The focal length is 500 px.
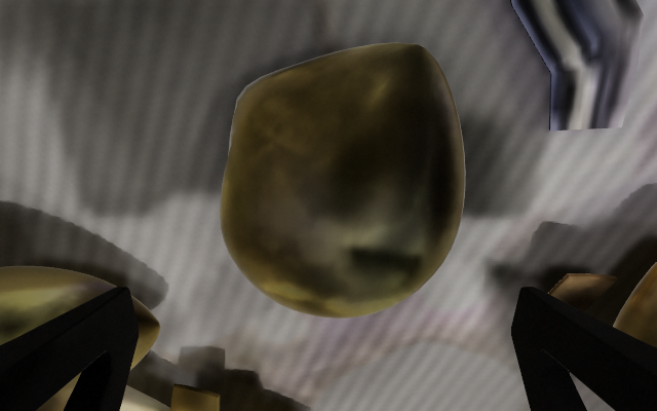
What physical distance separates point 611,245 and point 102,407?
159mm

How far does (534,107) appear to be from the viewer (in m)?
0.146

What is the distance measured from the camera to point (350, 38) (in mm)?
136

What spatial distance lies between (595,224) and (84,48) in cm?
16.5

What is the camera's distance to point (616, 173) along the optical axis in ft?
0.512

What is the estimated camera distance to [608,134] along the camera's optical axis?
5.89 inches

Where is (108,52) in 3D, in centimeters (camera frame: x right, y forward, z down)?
(-6.1, 13.8, -4.2)

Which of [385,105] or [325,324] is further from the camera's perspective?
[325,324]

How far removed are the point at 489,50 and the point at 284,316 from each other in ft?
0.373

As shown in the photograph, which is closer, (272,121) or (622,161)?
(272,121)

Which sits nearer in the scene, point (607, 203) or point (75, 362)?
point (75, 362)

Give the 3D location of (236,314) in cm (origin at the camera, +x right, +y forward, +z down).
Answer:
(-3.4, 18.5, 4.0)

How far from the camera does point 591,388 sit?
0.085m

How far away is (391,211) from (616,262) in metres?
0.097

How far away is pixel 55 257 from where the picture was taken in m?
0.172

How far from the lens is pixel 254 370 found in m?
0.199

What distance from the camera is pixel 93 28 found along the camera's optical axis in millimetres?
135

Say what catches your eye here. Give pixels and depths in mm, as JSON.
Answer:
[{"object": "gold ornament", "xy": [372, 136], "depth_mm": 121}]
